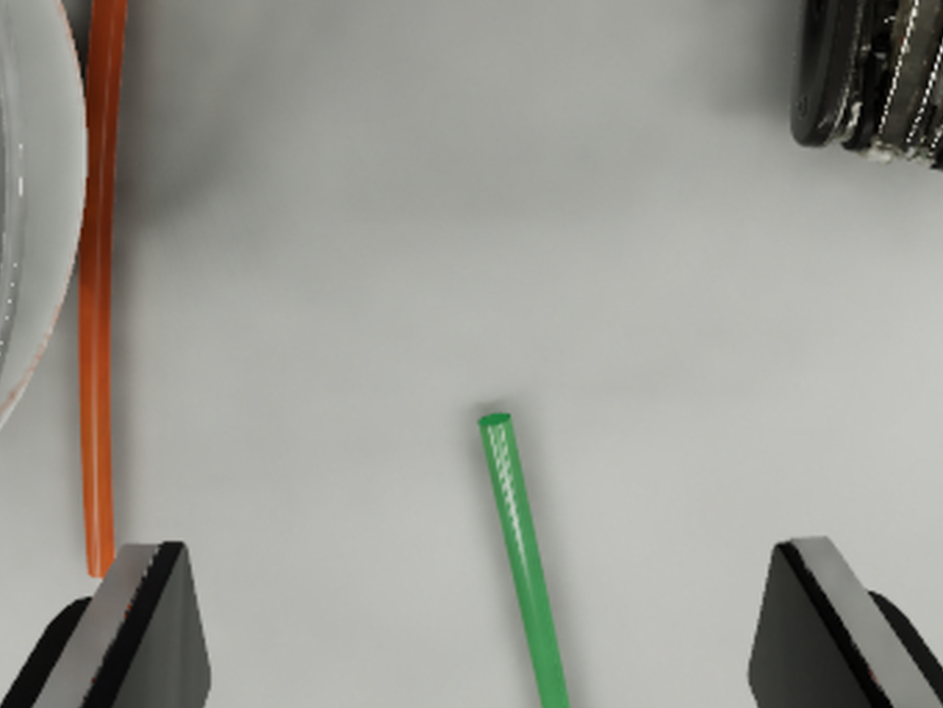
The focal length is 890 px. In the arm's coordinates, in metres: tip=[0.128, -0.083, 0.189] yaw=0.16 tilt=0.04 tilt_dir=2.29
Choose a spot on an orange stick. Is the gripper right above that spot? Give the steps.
Orange stick: at (95, 467)
Spot straight below the gripper: (474, 348)
Offset right in the picture ~ -0.090 m
Offset up in the picture ~ -0.027 m
Picture right, in the arm's axes = (cos(yaw), sin(yaw)) = (cos(0.16), sin(0.16)) = (0.987, 0.159)
Picture up, in the arm's axes = (-sin(yaw), cos(yaw)) = (-0.159, 0.987)
Move = offset right * picture right + offset up * picture up = -0.090 * (0.987, 0.159) + (-0.027) * (-0.159, 0.987) = (-0.085, -0.041) m
Goal = tip + move = (0.128, -0.083) + (-0.085, -0.041) = (0.043, -0.124) m
Distance to move = sqrt((-0.085)**2 + (-0.041)**2) = 0.094 m
Lined up (within 0.02 m)? 0.094 >= 0.02, so no
